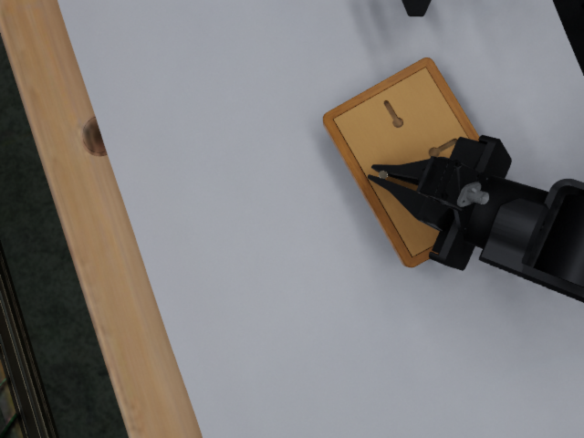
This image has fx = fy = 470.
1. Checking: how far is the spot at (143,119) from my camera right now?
544 millimeters.
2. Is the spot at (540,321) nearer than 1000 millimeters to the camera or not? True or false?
True.
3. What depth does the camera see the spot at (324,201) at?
507 millimeters.
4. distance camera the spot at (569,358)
464 millimeters.
